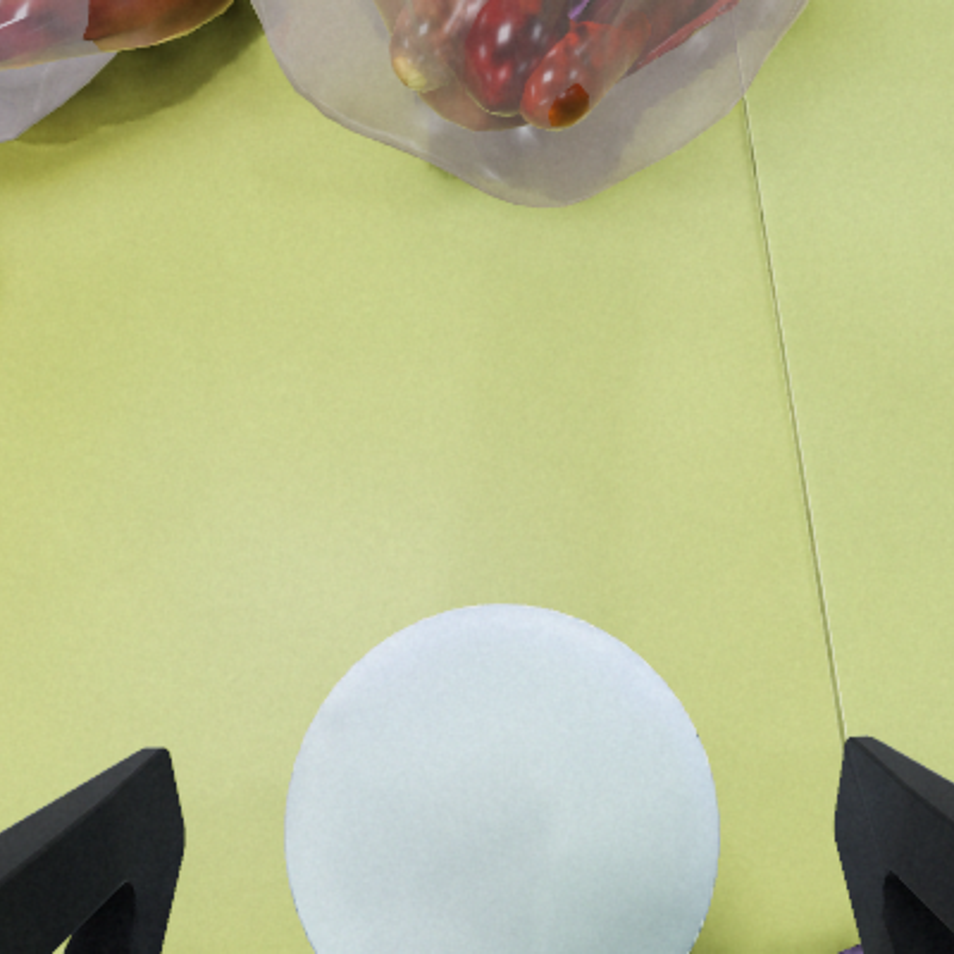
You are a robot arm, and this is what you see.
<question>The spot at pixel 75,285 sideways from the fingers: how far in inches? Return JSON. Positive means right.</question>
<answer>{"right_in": -5.6}</answer>
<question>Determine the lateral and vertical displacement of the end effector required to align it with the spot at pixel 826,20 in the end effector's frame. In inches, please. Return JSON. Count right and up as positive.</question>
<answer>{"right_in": 4.5, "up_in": 3.3}</answer>
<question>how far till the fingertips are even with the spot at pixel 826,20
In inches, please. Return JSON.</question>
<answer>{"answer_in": 12.0}</answer>
